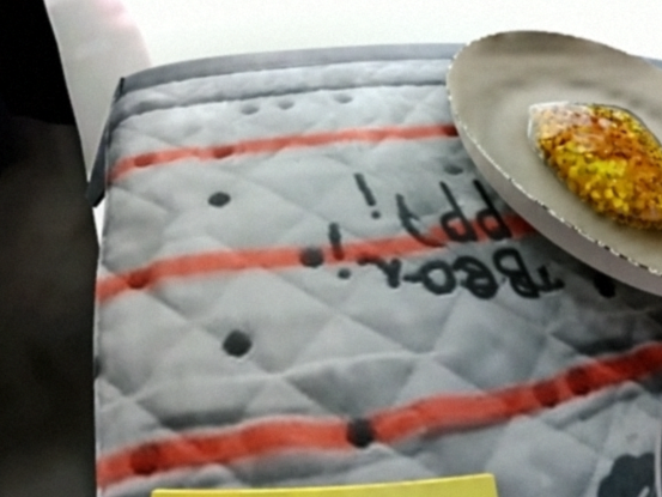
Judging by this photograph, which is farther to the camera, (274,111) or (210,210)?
(274,111)

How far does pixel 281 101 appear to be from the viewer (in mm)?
257

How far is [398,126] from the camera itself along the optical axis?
24.5cm

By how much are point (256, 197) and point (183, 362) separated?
79 millimetres

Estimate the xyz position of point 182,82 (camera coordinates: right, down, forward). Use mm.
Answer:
(-82, -96, 272)

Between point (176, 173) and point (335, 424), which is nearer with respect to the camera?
point (335, 424)

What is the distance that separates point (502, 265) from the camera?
189mm

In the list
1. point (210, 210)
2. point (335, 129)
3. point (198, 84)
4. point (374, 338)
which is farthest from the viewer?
point (198, 84)

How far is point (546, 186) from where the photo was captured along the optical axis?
218 mm

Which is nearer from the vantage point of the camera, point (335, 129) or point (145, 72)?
point (335, 129)

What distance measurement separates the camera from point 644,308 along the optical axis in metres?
0.18

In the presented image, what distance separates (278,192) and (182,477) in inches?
4.75

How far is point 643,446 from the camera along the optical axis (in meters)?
0.14

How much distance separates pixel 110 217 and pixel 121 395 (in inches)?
3.31

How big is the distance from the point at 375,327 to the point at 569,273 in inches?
3.31

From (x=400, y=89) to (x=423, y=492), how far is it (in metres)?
0.23

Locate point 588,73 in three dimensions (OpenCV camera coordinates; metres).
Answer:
(0.163, -0.116, 0.289)

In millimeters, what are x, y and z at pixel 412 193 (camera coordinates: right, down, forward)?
(34, -23, 213)

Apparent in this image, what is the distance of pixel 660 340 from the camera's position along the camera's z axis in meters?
0.17

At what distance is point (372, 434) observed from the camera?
14.4 cm

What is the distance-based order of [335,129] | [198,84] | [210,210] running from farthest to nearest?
[198,84], [335,129], [210,210]

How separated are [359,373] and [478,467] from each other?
0.05m

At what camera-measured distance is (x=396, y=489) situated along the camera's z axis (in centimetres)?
7.7
